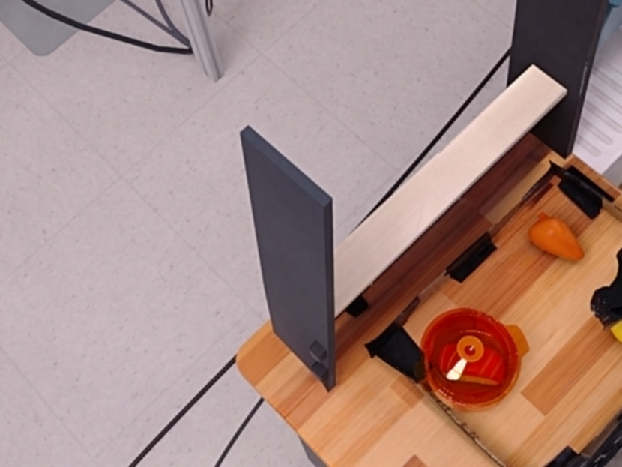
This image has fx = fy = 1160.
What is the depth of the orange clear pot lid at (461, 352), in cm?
99.9
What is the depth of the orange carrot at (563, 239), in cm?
103.6
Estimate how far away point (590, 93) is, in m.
1.202
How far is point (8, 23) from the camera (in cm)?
200.4
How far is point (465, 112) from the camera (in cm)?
179.9
